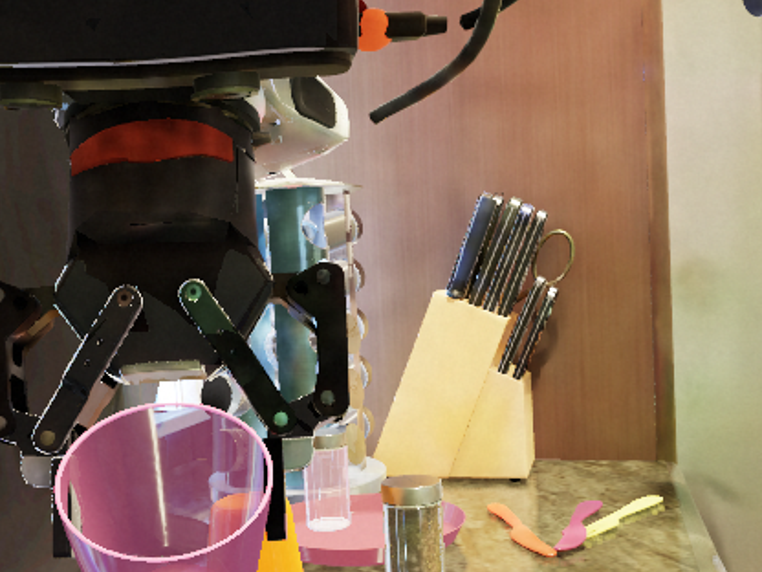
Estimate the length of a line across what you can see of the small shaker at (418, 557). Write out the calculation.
Physical size ≈ 4.2 cm
Edge pixels: (385, 559), (445, 556)
Apparent size = sqrt((445 - 385)^2 + (559 - 556)^2) = 60 px
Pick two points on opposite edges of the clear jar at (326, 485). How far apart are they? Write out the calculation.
Physical size ≈ 7.7 cm
Edge pixels: (324, 449), (329, 531)
Apparent size = sqrt((329 - 324)^2 + (531 - 449)^2) = 82 px
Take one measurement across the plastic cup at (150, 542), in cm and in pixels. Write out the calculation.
Physical size ≈ 7.0 cm
Edge pixels: (81, 570), (271, 494)
Apparent size = sqrt((271 - 81)^2 + (570 - 494)^2) = 205 px
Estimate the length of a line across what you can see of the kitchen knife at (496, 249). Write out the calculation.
Physical size ≈ 12.7 cm
Edge pixels: (473, 306), (517, 198)
Apparent size = sqrt((517 - 473)^2 + (306 - 198)^2) = 117 px
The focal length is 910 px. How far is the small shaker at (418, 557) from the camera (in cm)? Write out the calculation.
Depth = focal length * physical size / apparent size = 910 * 4.2 / 60 = 63.7 cm
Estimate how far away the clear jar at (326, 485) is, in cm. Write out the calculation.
Depth = focal length * physical size / apparent size = 910 * 7.7 / 82 = 85.5 cm
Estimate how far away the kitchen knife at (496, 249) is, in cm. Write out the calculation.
Depth = focal length * physical size / apparent size = 910 * 12.7 / 117 = 98.8 cm
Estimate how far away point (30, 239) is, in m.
0.88
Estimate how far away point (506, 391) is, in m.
1.01
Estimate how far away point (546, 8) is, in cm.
108.9
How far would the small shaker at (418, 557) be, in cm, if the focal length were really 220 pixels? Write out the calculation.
Depth = focal length * physical size / apparent size = 220 * 4.2 / 60 = 15.4 cm
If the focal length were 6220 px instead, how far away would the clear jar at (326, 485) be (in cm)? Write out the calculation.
Depth = focal length * physical size / apparent size = 6220 * 7.7 / 82 = 584.1 cm
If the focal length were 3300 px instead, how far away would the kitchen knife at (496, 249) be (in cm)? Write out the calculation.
Depth = focal length * physical size / apparent size = 3300 * 12.7 / 117 = 358.2 cm
